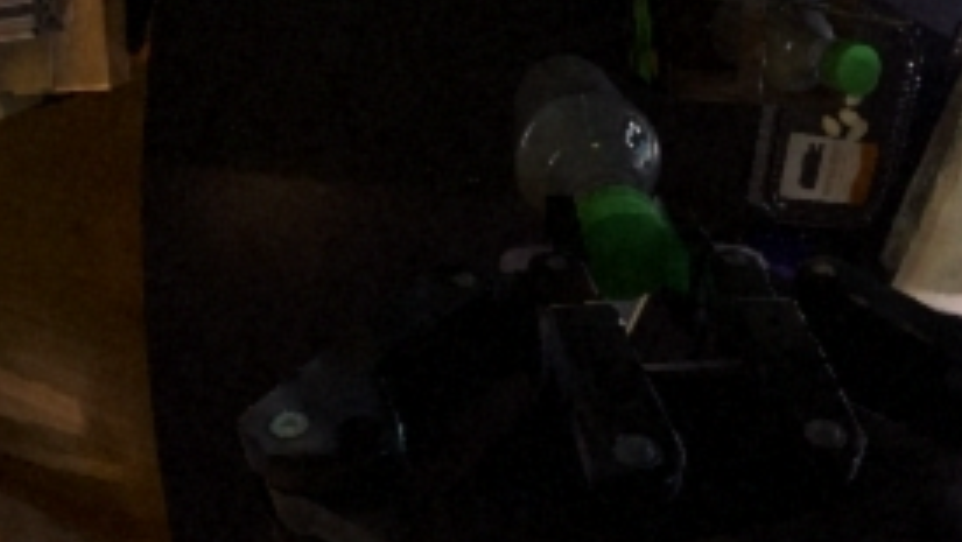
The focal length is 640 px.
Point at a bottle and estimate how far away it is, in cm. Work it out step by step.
Location: (617, 141)
Opposite edges: (514, 144), (647, 118)
Size in pixels = sqrt((647 - 514)^2 + (144 - 118)^2) = 136 px
True size ≈ 4.5 cm
Distance from the camera = focal length * true size / size in pixels = 640 * 4.5 / 136 = 21.2 cm
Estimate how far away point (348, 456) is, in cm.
7.6
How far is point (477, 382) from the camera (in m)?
0.126
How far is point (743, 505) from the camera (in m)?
0.070
